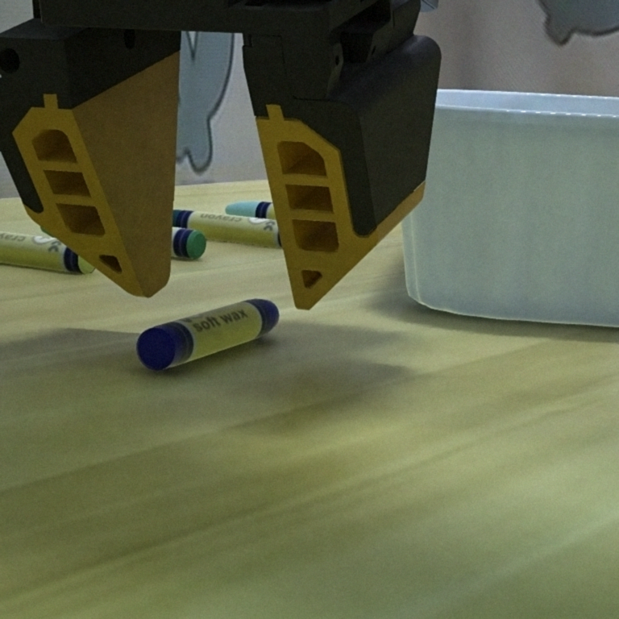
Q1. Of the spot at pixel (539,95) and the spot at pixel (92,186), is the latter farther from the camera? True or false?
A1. false

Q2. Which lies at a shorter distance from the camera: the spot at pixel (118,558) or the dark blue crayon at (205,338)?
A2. the spot at pixel (118,558)

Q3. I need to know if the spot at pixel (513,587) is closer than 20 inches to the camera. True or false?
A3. true

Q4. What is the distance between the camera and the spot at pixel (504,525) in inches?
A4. about 12.0 inches

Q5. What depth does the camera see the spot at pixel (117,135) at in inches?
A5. about 17.9 inches

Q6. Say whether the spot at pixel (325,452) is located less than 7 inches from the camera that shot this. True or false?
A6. false

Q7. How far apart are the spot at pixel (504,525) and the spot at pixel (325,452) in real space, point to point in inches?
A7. about 2.2 inches

